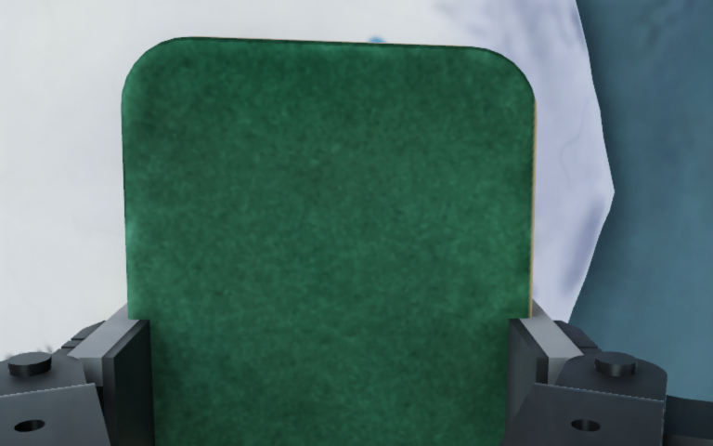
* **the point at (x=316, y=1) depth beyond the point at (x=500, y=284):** 3.0 centimetres
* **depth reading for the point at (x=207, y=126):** 11.4 centimetres
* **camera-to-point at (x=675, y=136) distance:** 18.0 centimetres
